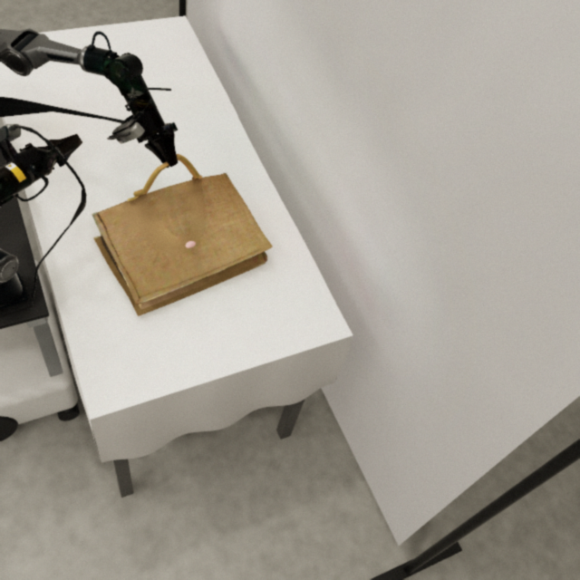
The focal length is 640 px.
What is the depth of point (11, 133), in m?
1.237
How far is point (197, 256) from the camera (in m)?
1.620
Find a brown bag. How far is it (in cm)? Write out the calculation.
Location: (161, 224)
Edges: (112, 272), (241, 196)
Size in the image = sqrt((241 - 112)^2 + (272 - 196)^2) = 150 px
Actual size: about 38.9 cm
Distance from the camera = focal length * actual size / size in the image = 640 * 38.9 / 150 = 166.0 cm
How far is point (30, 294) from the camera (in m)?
1.471
